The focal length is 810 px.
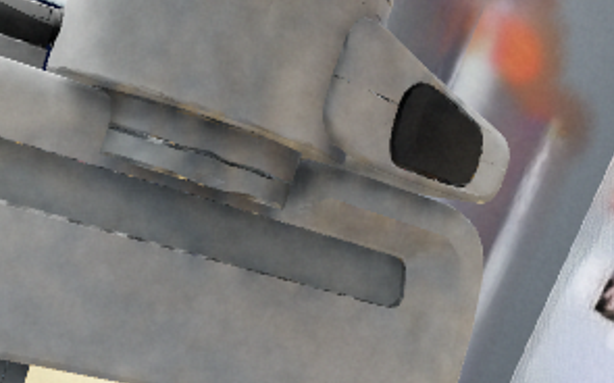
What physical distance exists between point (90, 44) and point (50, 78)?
1.4 cm

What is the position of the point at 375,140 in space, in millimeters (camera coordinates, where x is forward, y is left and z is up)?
(218, -18, 13)

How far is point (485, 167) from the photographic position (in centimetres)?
23.6

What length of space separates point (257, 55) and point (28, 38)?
64 mm

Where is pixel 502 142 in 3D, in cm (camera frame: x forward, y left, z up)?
(23.7, -5.6, 1.4)

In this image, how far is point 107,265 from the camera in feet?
0.69

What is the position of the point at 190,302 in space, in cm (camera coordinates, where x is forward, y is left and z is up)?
(22.0, 3.2, -3.0)

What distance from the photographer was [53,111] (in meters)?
0.20

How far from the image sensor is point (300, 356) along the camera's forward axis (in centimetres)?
23.4

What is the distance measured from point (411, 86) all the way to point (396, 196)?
0.102 ft

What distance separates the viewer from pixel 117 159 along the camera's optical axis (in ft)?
0.69

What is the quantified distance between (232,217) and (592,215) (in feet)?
3.85

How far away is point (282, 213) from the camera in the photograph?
8.97 inches

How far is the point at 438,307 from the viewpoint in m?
0.25

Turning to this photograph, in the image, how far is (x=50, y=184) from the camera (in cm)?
20.7

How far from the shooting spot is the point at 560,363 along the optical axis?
1274 mm
